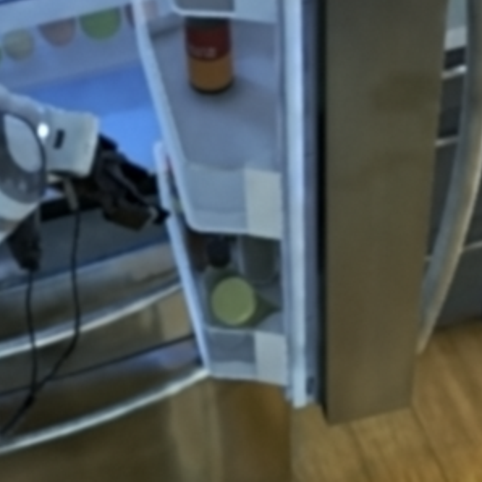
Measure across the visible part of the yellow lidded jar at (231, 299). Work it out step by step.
Real size ≈ 6.6 cm
Endpoints: (215, 288), (261, 321)
Size in pixels = √((261 − 215)² + (321 − 288)²) = 57 px
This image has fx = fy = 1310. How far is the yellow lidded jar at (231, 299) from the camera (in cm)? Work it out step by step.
Distance from the camera = focal length × real size ÷ size in pixels = 1310 × 6.6 ÷ 57 = 151.7 cm
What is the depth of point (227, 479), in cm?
236.2
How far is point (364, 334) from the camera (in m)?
1.459
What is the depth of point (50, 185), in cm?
142.0
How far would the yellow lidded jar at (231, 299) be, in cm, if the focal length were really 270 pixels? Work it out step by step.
Distance from the camera = focal length × real size ÷ size in pixels = 270 × 6.6 ÷ 57 = 31.3 cm
